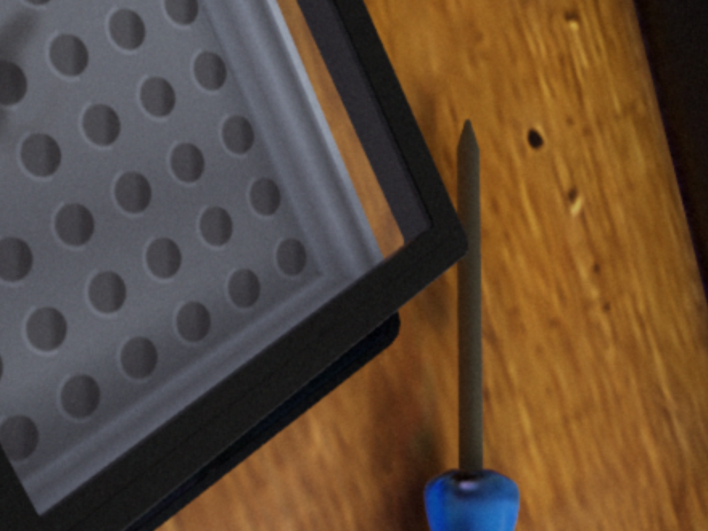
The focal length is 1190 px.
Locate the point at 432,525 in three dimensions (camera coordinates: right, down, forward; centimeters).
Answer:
(1.6, 5.5, 25.4)

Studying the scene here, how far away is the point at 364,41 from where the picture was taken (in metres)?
0.178

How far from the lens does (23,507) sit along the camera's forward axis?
128 millimetres

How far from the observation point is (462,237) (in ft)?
0.612

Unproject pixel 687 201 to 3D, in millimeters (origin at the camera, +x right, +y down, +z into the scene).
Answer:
(92, -18, 330)

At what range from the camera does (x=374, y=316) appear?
17.0 centimetres

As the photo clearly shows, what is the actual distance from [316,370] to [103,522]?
0.124ft

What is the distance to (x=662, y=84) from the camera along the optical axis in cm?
32.4

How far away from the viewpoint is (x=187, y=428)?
145 mm

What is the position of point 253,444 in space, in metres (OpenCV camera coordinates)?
(-0.015, 0.027, 0.177)

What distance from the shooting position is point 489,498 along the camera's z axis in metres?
0.247

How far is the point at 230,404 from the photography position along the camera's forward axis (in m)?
0.150

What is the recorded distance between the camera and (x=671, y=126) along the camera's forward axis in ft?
1.069
